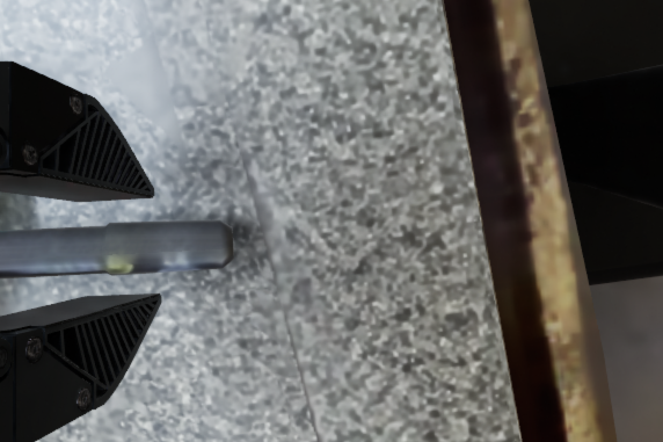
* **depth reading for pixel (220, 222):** 8.0 inches.
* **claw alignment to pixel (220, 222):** 1.2 inches right, 0.3 inches up.
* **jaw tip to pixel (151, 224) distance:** 0.5 inches.
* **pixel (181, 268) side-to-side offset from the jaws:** 0.7 inches right.
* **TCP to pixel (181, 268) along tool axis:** 0.4 inches.
